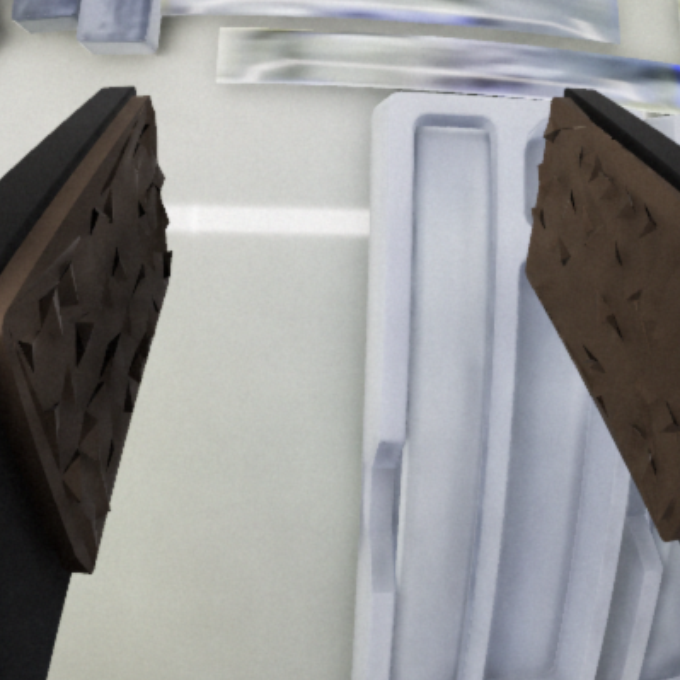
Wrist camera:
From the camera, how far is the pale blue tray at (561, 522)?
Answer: 24.9 centimetres.
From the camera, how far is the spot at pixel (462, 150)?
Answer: 20.5 centimetres.
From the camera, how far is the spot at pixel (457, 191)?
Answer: 20.5 centimetres.
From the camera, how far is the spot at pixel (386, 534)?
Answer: 24.2 centimetres.
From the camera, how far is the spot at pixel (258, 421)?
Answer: 24.1 centimetres.
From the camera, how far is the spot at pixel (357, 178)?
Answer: 23.1 centimetres.
